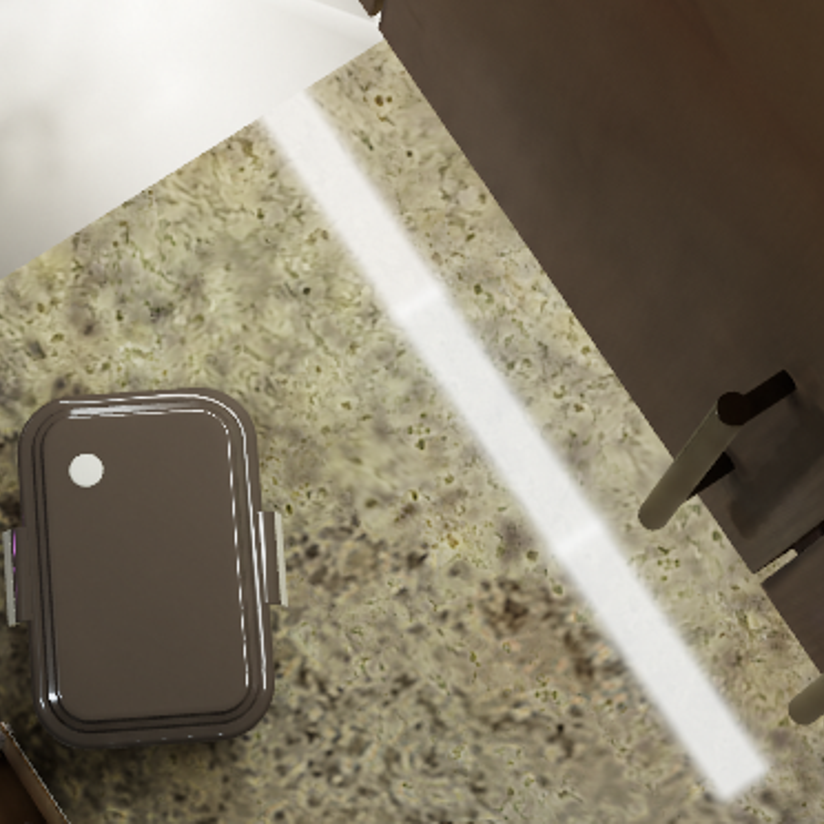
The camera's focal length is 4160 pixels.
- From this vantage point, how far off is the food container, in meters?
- Roughly 2.14 m
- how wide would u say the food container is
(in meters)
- Roughly 0.14 m
